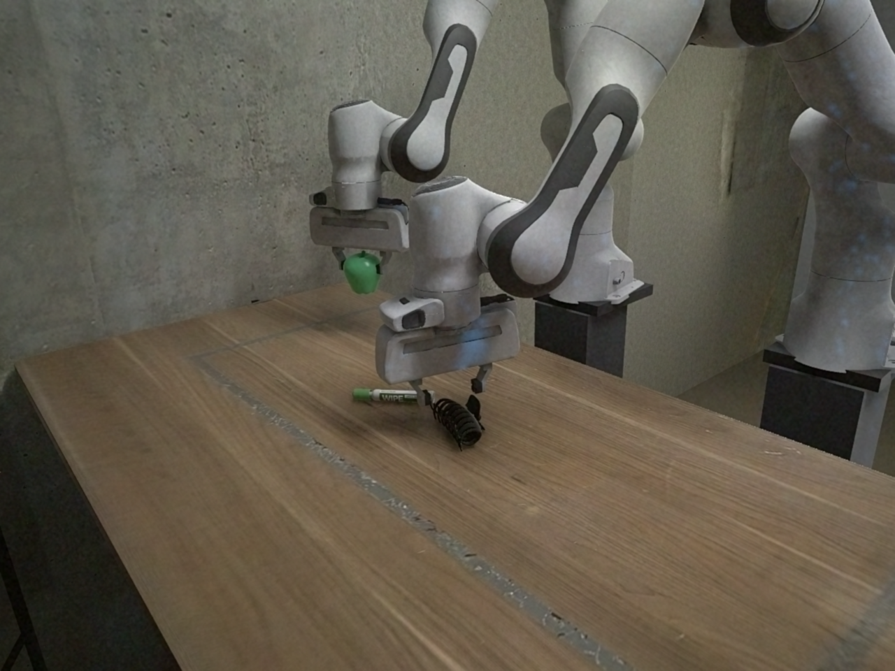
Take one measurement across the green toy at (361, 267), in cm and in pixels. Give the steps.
Real span ≈ 7.5 cm
Edges: (361, 253), (363, 293)
Span in pixels = √((363 - 361)² + (293 - 253)²) = 40 px
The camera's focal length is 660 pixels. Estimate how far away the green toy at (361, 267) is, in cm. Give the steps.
Depth = focal length × real span / span in pixels = 660 × 7.5 / 40 = 123.8 cm
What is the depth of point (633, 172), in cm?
224.9
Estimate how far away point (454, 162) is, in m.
1.75
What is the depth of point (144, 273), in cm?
131.8
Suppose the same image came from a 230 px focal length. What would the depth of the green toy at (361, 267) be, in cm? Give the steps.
Depth = focal length × real span / span in pixels = 230 × 7.5 / 40 = 43.1 cm
